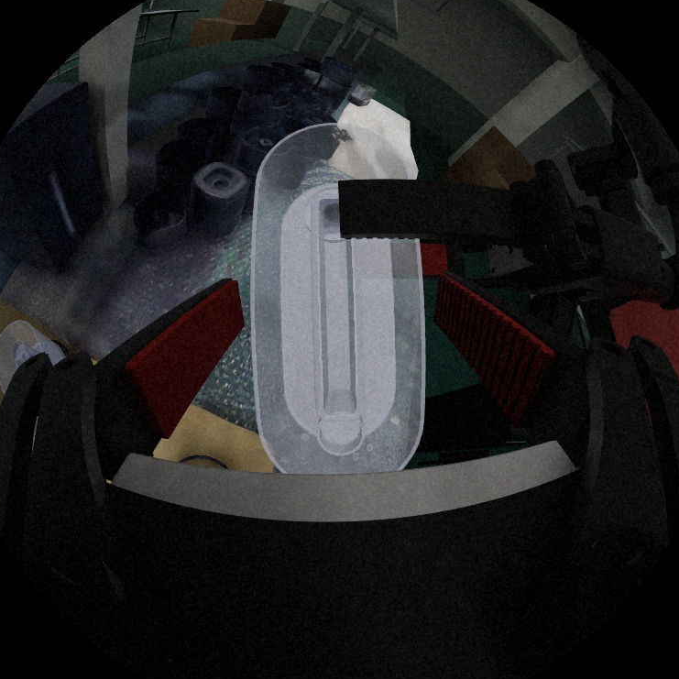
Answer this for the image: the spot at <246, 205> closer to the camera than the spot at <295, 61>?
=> yes
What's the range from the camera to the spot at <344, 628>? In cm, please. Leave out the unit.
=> 1.0
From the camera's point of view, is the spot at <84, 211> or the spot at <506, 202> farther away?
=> spot at <84, 211>
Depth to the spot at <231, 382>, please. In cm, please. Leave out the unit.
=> 31.1
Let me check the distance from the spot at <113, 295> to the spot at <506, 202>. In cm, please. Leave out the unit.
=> 40.9
